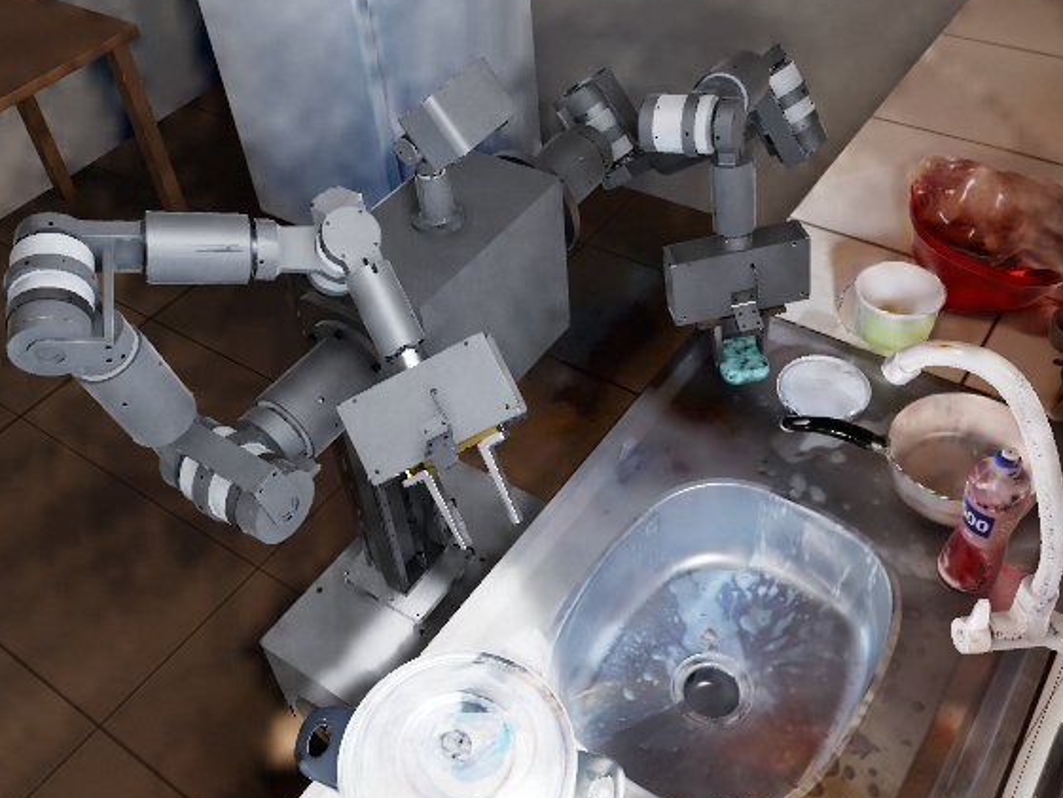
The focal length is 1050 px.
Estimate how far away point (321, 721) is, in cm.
105.9
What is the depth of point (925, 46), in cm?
251.7
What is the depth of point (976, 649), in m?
0.871
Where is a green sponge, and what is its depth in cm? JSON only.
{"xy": [749, 361], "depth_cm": 125.2}
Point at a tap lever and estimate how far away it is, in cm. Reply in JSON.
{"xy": [972, 637], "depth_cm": 86.7}
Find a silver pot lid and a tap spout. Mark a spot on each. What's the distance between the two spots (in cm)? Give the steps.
Silver pot lid: pixel (427, 791), depth ≈ 98.0 cm
Tap spout: pixel (1014, 387), depth ≈ 75.4 cm
Gap across the image ≈ 57.8 cm
Depth gap = 98.0 - 75.4 = 22.6 cm
Straight-line distance = √(gap across the image² + depth gap²) = √(57.8² + 22.6²) = 62.1 cm
